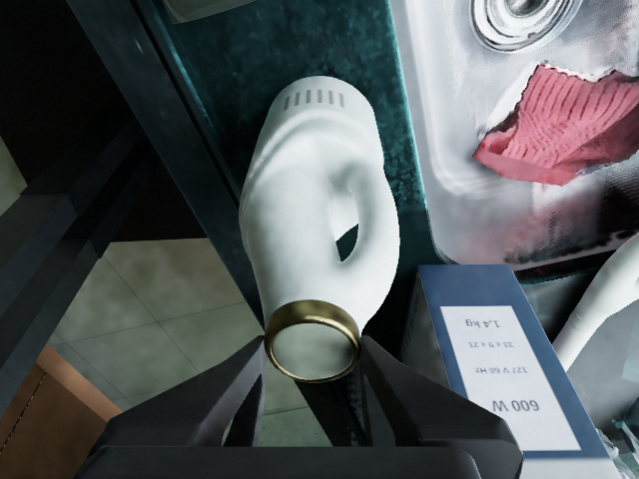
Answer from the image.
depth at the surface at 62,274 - 67.7 centimetres
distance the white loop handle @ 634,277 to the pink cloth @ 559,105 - 18.5 centimetres
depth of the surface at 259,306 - 40.4 centimetres
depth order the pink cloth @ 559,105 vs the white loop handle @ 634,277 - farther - the pink cloth
